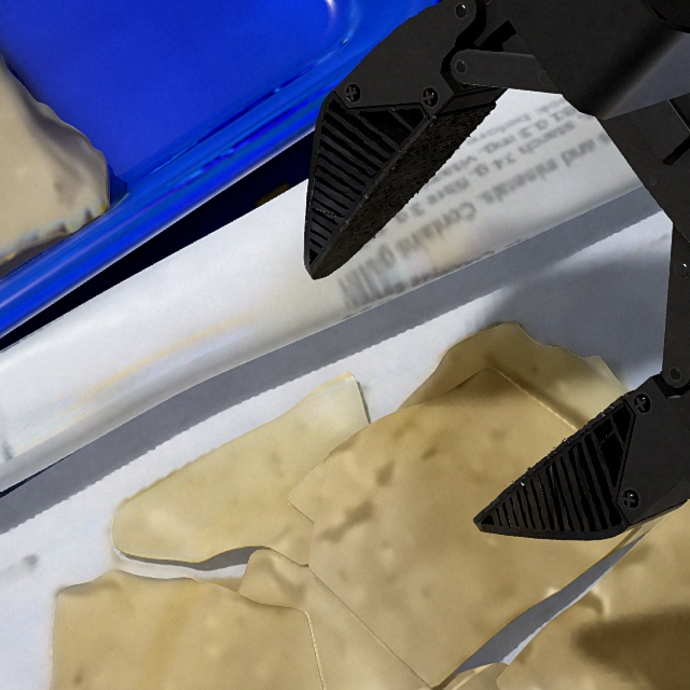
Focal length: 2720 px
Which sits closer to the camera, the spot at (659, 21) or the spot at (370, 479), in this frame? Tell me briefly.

That's the spot at (659, 21).

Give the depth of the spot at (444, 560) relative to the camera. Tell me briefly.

Roughly 76.3 cm.

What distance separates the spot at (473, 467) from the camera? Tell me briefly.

The spot at (473, 467) sits about 77.4 cm away.

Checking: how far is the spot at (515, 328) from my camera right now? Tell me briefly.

79.0 cm or so.

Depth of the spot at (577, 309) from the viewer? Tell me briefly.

That's 79.5 cm.

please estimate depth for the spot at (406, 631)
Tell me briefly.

Depth: 75.7 cm.

